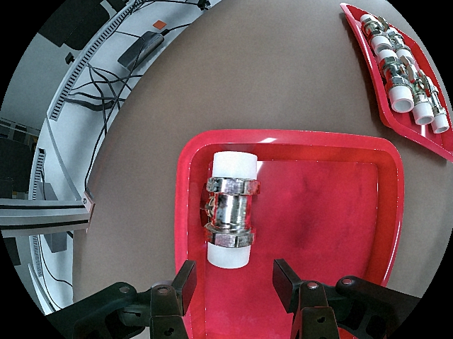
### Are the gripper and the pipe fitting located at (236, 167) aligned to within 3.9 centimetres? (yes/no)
no

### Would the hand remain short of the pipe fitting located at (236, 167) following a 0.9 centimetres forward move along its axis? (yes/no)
yes

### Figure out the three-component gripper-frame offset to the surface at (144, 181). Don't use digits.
twelve centimetres left / seven centimetres up / nine centimetres forward

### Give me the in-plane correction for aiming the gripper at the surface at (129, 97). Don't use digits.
eighteen centimetres left / twenty-two centimetres up

